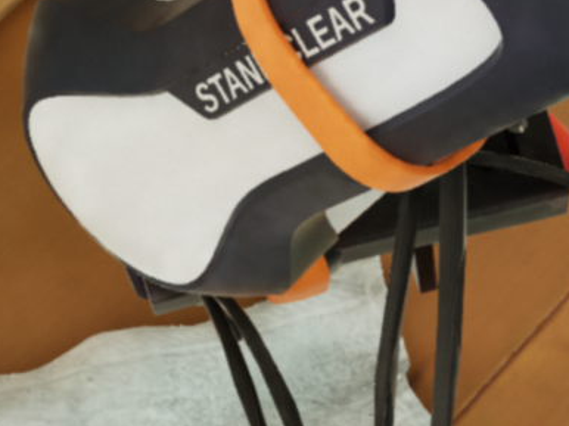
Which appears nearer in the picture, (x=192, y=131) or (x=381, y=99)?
(x=381, y=99)

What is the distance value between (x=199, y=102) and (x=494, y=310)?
0.441 m

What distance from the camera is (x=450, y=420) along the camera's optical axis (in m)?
0.613

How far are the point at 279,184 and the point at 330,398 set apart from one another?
413mm

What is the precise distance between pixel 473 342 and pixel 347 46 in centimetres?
48.3

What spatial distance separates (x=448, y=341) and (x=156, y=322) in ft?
1.435

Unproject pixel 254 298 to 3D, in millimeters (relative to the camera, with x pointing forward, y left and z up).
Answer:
(1037, 12, -35)

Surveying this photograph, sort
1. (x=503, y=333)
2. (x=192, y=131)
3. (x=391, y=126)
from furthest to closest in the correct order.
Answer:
(x=503, y=333) → (x=192, y=131) → (x=391, y=126)

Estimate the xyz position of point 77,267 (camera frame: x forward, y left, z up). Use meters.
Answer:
(1.058, 0.087, -0.023)

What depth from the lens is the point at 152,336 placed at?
1004 millimetres

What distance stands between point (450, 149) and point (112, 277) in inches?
20.29

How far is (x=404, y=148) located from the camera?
1.820 ft

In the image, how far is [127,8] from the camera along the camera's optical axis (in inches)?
24.59

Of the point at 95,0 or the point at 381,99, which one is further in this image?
the point at 95,0

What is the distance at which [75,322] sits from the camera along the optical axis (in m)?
1.041

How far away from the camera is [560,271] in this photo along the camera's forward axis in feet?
3.366

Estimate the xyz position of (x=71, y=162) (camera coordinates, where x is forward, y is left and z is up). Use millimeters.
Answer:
(648, 55, 13)

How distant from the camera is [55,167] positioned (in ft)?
2.159

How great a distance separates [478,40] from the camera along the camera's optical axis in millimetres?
513

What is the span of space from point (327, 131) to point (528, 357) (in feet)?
1.502

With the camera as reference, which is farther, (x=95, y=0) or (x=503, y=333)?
(x=503, y=333)

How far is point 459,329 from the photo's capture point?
611 millimetres

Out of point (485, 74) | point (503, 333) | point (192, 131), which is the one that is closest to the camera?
point (485, 74)
